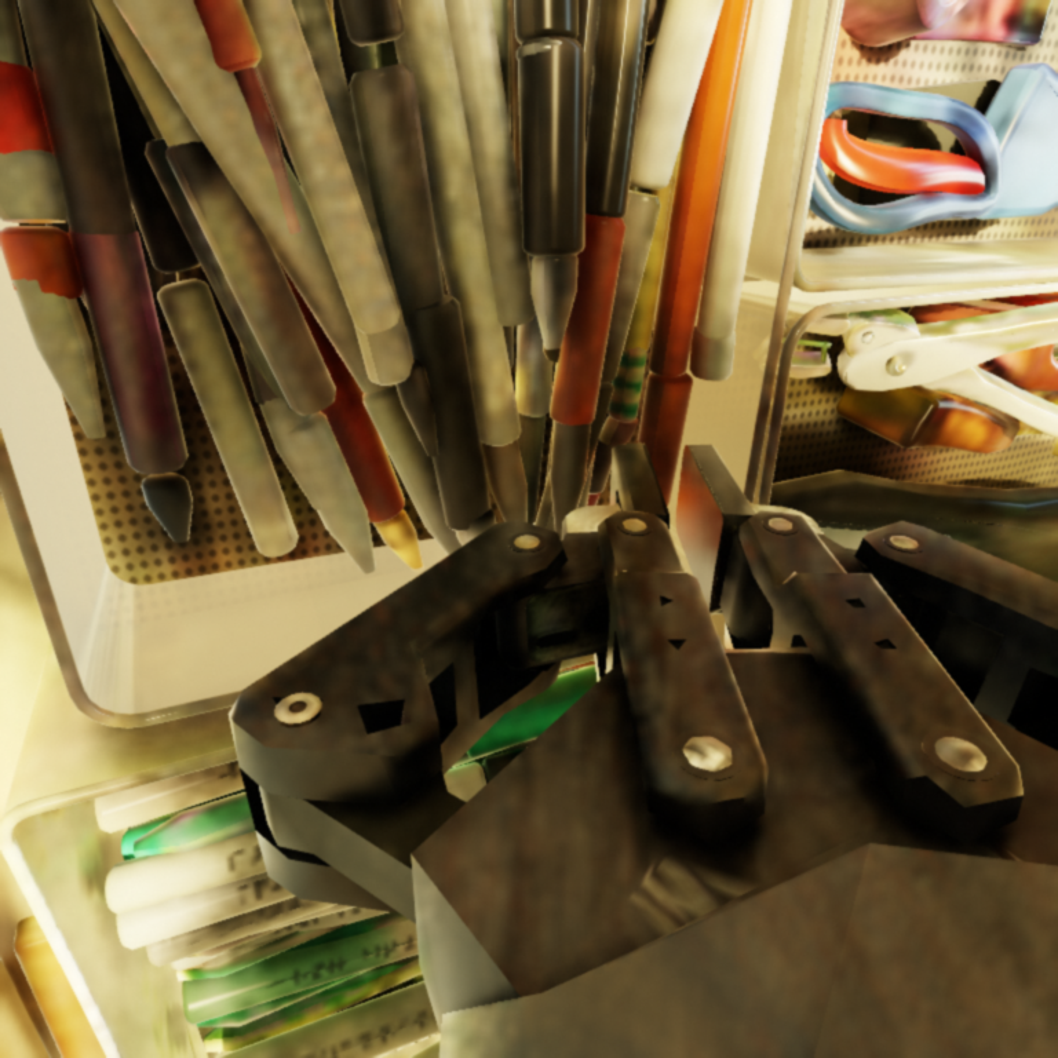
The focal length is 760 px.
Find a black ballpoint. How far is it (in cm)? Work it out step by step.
Position in the image: (548, 181)
Opposite edges: (520, 175), (585, 173)
Apparent size = sqrt((585 - 520)^2 + (175 - 173)^2) = 65 px
Physical size ≈ 1.1 cm
Distance = focal length * physical size / apparent size = 760 * 1.1 / 65 = 12.9 cm
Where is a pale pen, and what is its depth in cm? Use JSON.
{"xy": [491, 376], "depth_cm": 14.9}
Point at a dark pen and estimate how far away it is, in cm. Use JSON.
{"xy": [389, 135], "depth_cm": 12.1}
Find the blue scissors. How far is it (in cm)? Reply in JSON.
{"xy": [1020, 112], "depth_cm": 18.3}
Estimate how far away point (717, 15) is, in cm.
13.0
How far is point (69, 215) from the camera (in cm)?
11.8
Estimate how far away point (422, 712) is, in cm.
8.6
